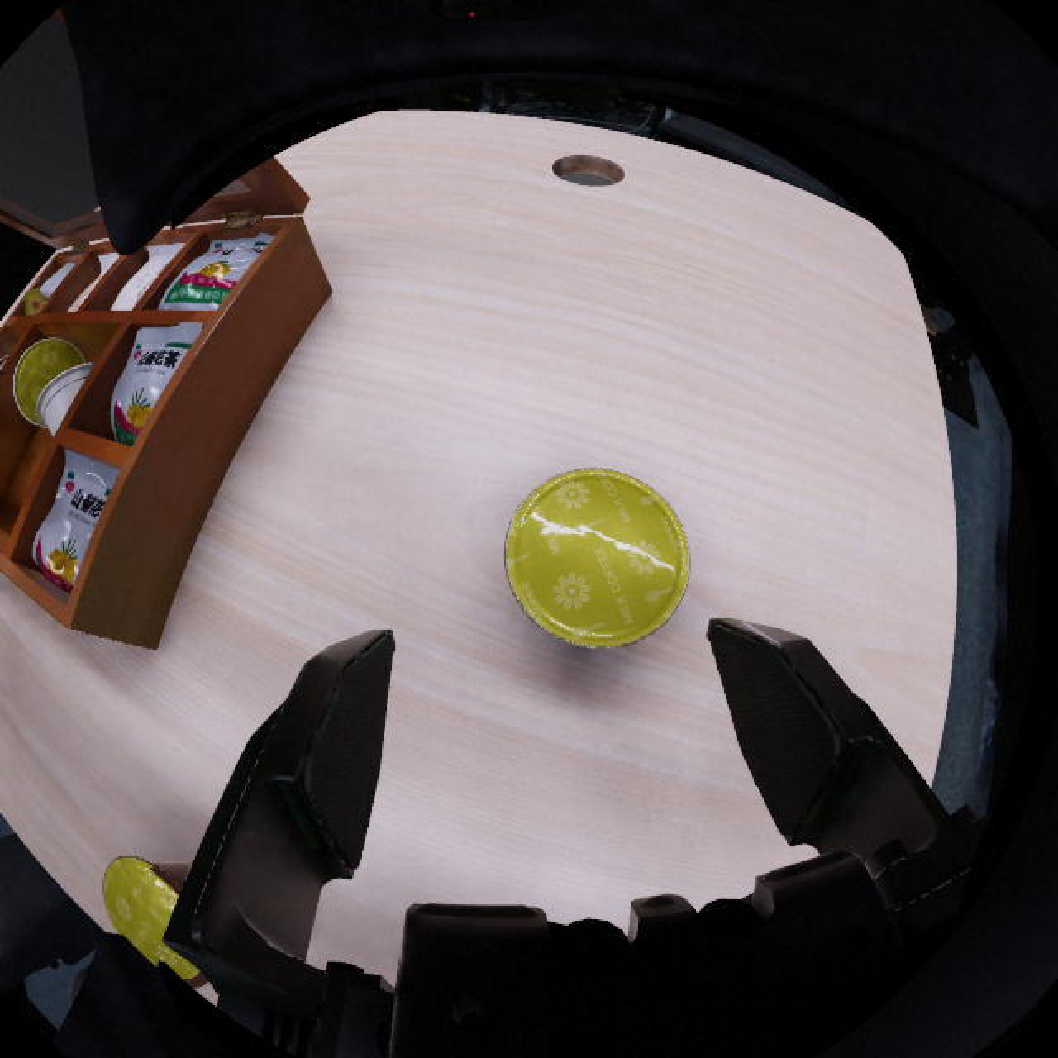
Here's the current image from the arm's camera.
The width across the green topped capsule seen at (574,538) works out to 5.3 cm.
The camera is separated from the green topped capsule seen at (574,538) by 13.3 cm.
